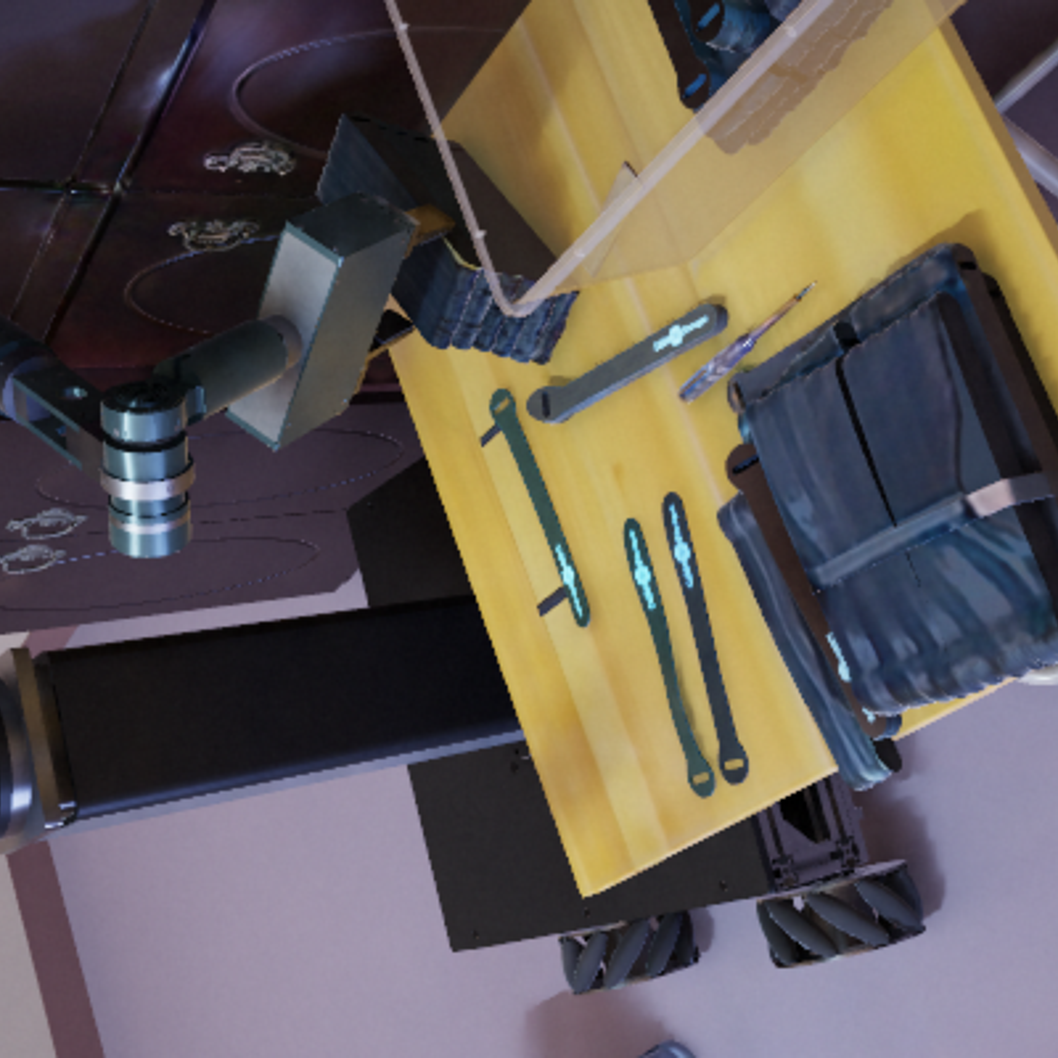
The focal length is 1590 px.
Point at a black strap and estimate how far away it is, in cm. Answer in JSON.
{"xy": [720, 704], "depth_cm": 107.1}
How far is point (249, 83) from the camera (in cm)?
137.1
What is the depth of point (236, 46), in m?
1.323
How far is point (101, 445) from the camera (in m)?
0.901
